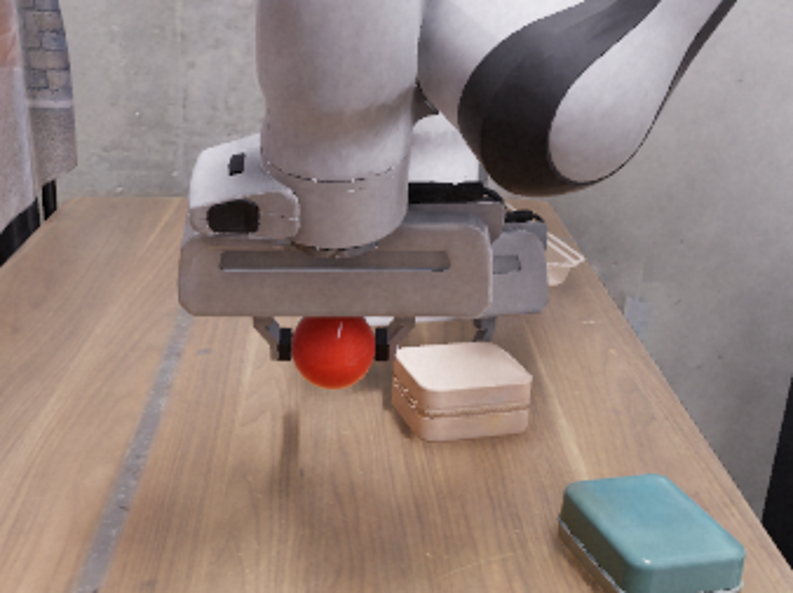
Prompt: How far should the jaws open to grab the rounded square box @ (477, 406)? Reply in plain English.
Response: About 12.0 cm.

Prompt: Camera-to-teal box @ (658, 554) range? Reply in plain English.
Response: 66.6 cm, roughly.

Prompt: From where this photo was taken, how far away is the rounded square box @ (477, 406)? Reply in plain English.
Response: Close to 89.4 cm.

